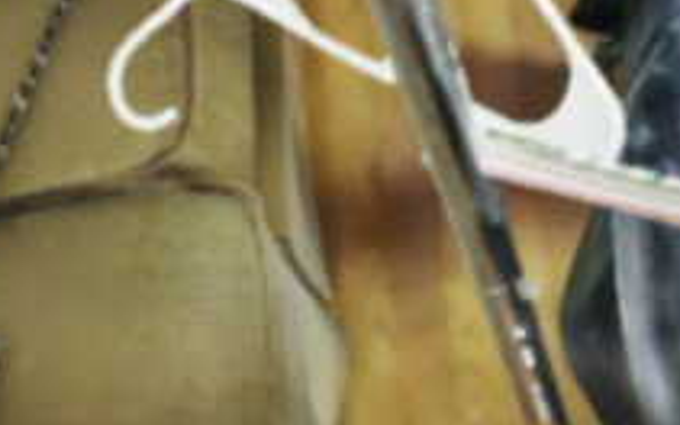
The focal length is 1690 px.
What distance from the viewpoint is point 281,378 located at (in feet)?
3.919

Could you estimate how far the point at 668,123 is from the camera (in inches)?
33.34

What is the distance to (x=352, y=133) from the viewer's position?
1781 millimetres

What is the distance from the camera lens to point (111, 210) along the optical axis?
4.099ft

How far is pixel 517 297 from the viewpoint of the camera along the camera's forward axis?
33.62 inches

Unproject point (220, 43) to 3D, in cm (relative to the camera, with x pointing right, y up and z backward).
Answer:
(-9.1, 13.0, -131.3)

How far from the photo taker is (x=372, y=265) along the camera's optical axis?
170.4 centimetres

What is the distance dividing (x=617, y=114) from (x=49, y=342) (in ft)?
1.767

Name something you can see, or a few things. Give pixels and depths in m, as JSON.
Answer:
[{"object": "white hanger", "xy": [591, 107], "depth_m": 0.800}]

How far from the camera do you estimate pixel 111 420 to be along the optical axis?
1153 millimetres

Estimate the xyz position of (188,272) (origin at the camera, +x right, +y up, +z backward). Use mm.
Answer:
(-107, -42, -1204)

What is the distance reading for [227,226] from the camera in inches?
48.41
